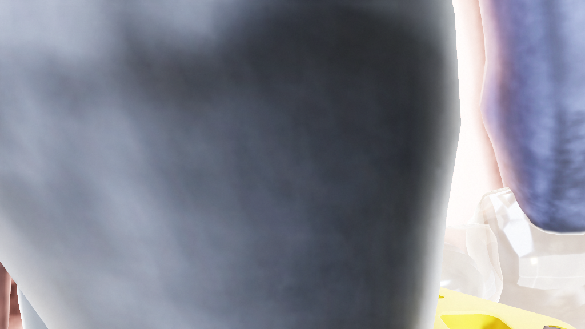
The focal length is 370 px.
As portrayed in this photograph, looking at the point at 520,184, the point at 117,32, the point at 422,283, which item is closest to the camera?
the point at 117,32

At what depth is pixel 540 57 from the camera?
14.4 centimetres

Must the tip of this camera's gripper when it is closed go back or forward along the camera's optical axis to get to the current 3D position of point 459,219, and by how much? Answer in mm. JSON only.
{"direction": "forward", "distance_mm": 142}

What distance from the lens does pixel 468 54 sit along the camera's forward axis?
19.1 cm

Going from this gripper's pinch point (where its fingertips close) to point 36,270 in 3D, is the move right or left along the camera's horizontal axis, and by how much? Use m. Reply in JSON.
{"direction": "left", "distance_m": 0.028}

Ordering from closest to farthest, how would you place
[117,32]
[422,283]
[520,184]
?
[117,32] < [422,283] < [520,184]

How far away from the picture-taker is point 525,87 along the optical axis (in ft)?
0.51

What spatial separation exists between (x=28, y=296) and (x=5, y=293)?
25.2cm

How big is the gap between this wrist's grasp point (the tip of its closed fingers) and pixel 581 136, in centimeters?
14.0

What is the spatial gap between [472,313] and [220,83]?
6.8 centimetres

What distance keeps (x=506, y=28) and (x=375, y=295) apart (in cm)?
15.0

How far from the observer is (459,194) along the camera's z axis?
227mm

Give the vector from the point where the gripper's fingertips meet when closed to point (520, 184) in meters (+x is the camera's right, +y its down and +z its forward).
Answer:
(0.113, -0.023, 0.089)

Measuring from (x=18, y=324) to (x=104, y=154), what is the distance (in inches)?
12.81

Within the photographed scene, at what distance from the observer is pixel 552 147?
15.9cm

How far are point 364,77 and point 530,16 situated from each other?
0.14 m

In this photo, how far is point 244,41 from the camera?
0.092ft

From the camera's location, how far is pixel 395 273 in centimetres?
4.4

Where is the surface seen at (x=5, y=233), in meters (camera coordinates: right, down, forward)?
(-0.028, 0.007, 0.036)

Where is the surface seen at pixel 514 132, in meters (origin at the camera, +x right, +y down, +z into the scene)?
(0.103, -0.015, 0.170)

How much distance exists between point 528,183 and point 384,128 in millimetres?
177

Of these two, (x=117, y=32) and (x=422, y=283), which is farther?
(x=422, y=283)

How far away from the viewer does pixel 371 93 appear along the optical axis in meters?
0.03

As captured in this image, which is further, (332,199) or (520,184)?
(520,184)

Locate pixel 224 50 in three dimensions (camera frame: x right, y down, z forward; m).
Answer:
(-0.005, -0.009, 0.028)

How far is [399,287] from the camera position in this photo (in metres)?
0.04

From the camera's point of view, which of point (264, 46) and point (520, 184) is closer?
point (264, 46)
